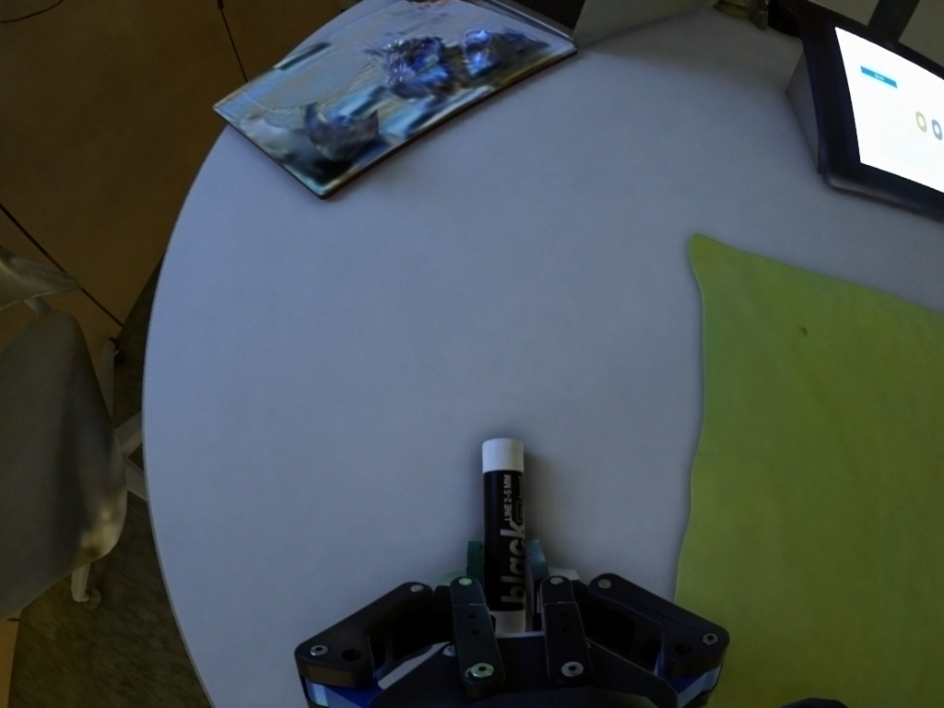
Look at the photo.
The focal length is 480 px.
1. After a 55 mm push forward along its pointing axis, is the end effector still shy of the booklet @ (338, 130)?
yes
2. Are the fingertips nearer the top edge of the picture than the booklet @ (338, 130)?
no
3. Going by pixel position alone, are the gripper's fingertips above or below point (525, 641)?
above
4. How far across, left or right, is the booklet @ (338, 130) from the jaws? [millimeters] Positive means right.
-105
